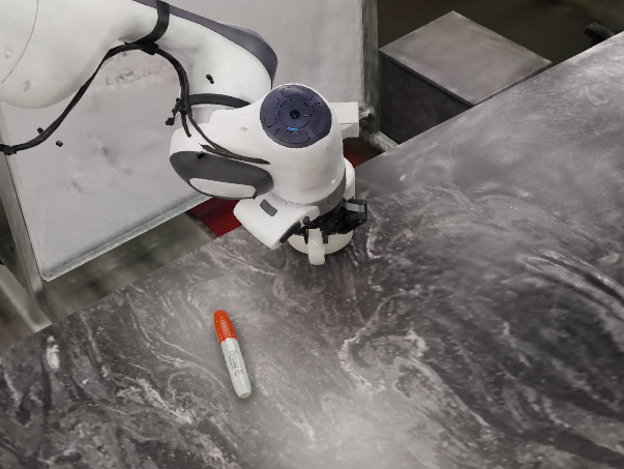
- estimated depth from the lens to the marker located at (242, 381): 1.32 m.
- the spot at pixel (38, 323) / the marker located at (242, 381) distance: 1.61 m.
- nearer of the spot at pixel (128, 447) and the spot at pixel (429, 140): The spot at pixel (128, 447).
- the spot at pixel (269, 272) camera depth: 1.48 m.
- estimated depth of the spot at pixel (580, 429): 1.26 m.
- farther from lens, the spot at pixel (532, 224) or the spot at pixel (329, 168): The spot at pixel (532, 224).
